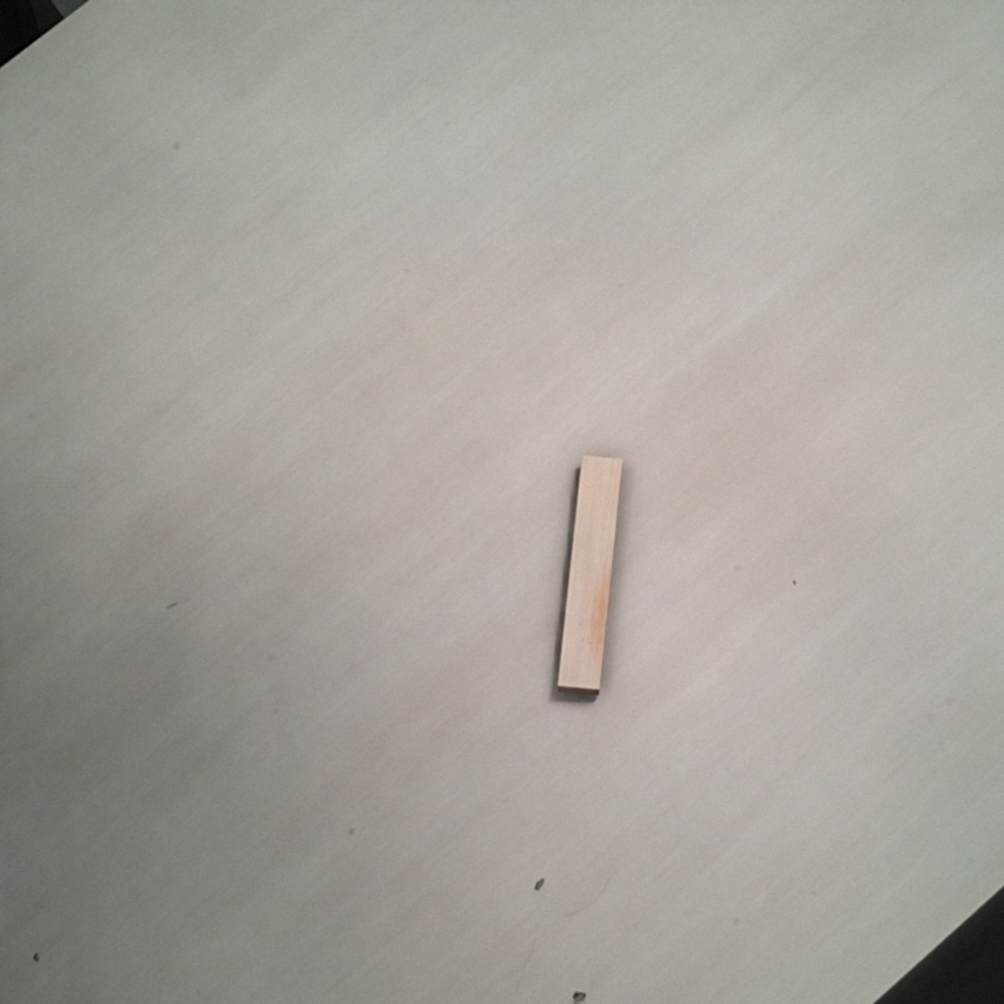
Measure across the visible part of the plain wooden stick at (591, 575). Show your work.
Real size ≈ 1.7 cm
Edge pixels: (569, 573), (610, 577)
Apparent size = √((610 - 569)² + (577 - 573)²) = 41 px
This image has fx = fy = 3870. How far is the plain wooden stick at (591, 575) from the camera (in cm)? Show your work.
Depth = focal length · real size / apparent size = 3870 · 1.7 / 41 = 160.5 cm
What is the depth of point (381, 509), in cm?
166.5
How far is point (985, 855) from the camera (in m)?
1.597
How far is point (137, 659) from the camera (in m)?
1.641
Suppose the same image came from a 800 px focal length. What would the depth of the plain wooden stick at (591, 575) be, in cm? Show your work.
Depth = focal length · real size / apparent size = 800 · 1.7 / 41 = 33.2 cm
